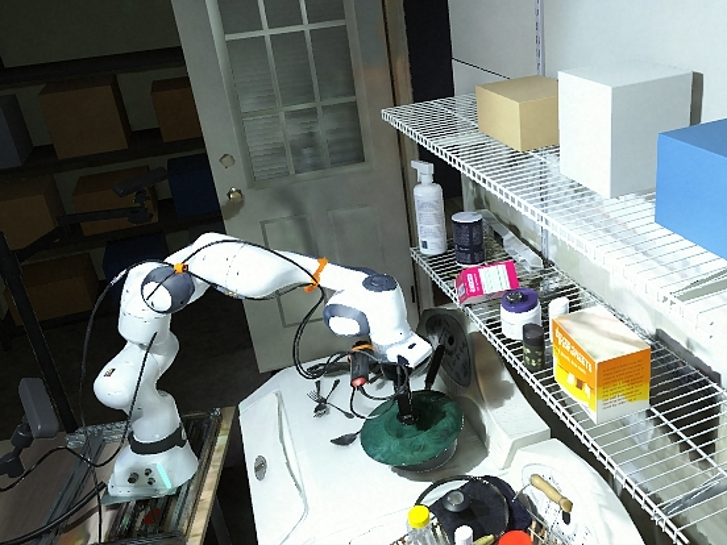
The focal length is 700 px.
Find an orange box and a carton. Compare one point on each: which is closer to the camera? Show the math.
Orange box: pixel (609, 375), depth ≈ 125.0 cm
Carton: pixel (509, 112), depth ≈ 152.9 cm
Depths: 125.0 < 152.9
Closer to the camera: orange box
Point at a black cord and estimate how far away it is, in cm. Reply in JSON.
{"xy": [38, 533], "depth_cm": 168.2}
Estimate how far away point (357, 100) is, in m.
2.943
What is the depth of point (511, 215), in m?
2.109
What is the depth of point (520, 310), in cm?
152.9
